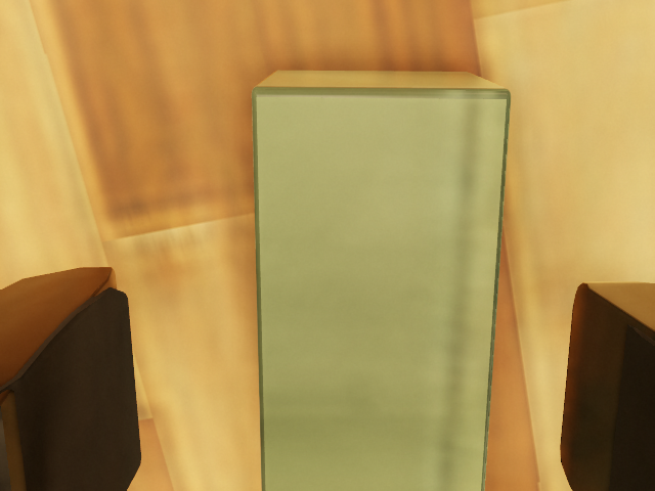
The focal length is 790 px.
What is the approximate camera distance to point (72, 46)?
0.114 metres

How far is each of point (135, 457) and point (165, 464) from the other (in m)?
0.043

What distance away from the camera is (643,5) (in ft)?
0.362

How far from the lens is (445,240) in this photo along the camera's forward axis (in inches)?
3.56

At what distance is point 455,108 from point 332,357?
0.033m

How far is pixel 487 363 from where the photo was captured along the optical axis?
95mm

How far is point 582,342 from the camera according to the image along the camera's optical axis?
88 millimetres

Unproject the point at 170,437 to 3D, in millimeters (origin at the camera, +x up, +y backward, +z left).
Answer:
(-32, -132, 26)

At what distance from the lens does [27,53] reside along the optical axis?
0.376ft

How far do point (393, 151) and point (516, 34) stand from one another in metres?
0.037

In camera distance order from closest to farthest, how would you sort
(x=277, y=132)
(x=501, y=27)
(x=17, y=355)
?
(x=17, y=355) < (x=277, y=132) < (x=501, y=27)

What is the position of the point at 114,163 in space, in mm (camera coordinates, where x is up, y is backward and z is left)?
(12, -119, 32)

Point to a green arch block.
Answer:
(394, 392)

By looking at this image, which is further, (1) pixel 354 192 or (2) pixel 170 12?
(2) pixel 170 12

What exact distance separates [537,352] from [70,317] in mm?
80

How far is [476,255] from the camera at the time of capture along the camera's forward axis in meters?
0.091

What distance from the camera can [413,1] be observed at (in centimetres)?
11.1

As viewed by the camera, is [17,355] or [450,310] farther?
[450,310]
